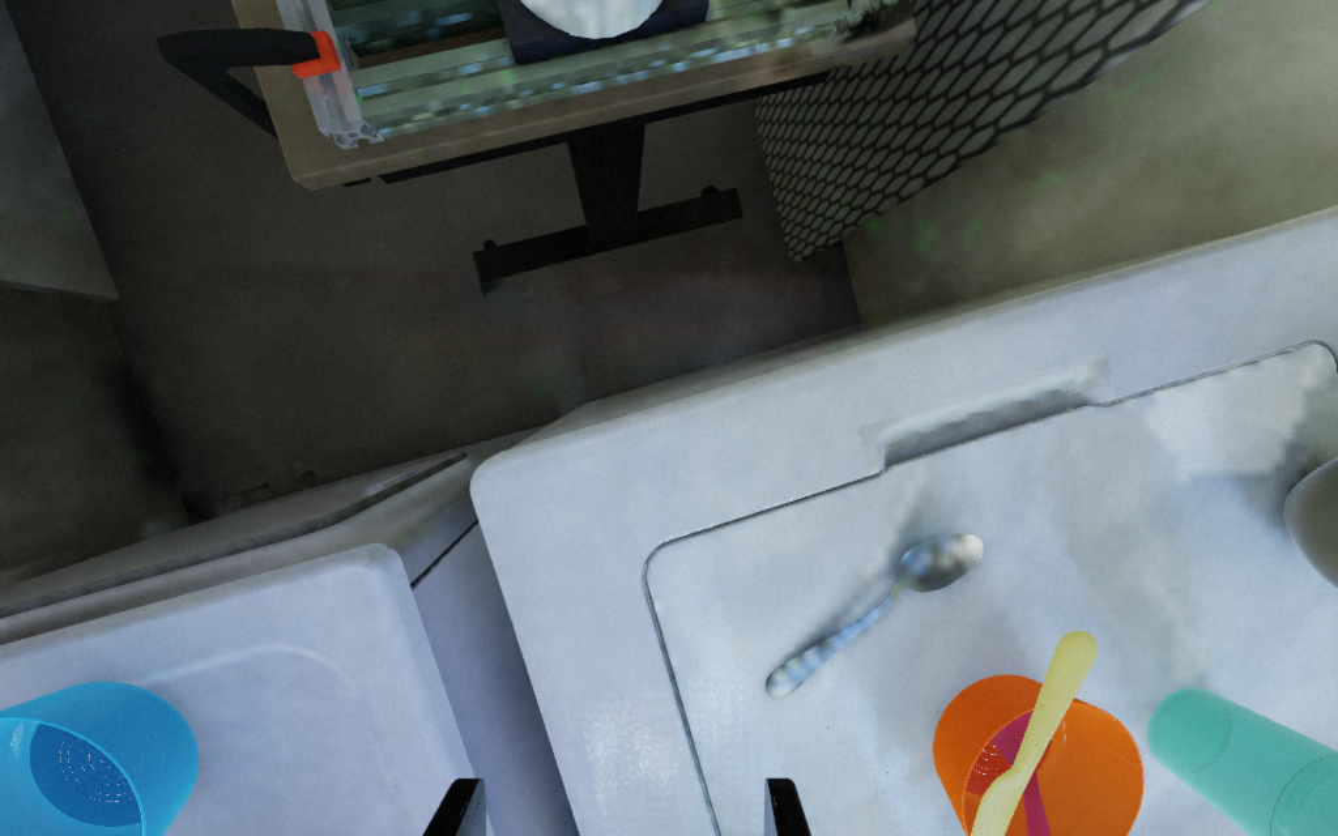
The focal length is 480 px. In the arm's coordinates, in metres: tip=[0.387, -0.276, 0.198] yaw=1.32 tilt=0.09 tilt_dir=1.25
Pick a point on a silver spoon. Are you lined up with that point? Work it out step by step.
Silver spoon: at (934, 558)
Where the gripper would land: (624, 550)
Offset right in the image: about 0.204 m
Offset up in the image: about -0.009 m
Image right, in the arm's axes = (cos(yaw), sin(yaw)) = (cos(1.32), sin(1.32)) = (0.248, 0.969)
Image up, in the arm's axes = (-sin(yaw), cos(yaw)) = (-0.969, 0.248)
Move = offset right * image right + offset up * image up = 0.204 * (0.248, 0.969) + (-0.009) * (-0.969, 0.248) = (0.059, 0.195) m
Goal = tip + move = (0.387, -0.276) + (0.059, 0.195) = (0.446, -0.081) m
Distance to move = sqrt(0.059^2 + 0.195^2) = 0.204 m
Lined up (within 0.02 m)? 0.204 >= 0.02, so no
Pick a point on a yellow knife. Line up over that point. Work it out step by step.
Yellow knife: at (1055, 698)
Where the gripper would land: (624, 550)
Offset right in the image: about 0.247 m
Offset up in the image: about -0.074 m
Image right, in the arm's axes = (cos(yaw), sin(yaw)) = (cos(1.32), sin(1.32)) = (0.248, 0.969)
Image up, in the arm's axes = (-sin(yaw), cos(yaw)) = (-0.969, 0.248)
Move = offset right * image right + offset up * image up = 0.247 * (0.248, 0.969) + (-0.074) * (-0.969, 0.248) = (0.133, 0.221) m
Goal = tip + move = (0.387, -0.276) + (0.133, 0.221) = (0.520, -0.055) m
Distance to move = sqrt(0.133^2 + 0.221^2) = 0.258 m
Lined up before the move (within 0.02 m)? 0.258 >= 0.02, so no
